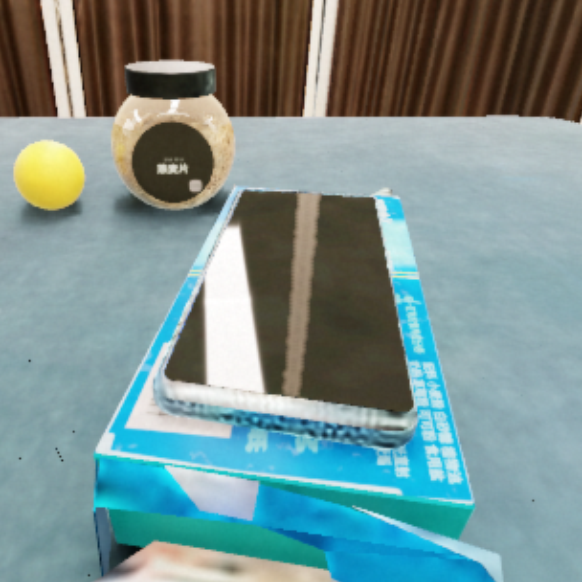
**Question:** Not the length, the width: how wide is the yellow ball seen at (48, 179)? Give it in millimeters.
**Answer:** Somewhere near 49 millimeters.

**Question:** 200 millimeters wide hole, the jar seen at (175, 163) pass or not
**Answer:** Yes.

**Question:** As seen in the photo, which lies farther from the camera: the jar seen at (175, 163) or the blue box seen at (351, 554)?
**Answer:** The jar is further.

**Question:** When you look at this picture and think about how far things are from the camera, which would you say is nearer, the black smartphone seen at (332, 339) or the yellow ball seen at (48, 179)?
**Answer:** That would be the black smartphone.

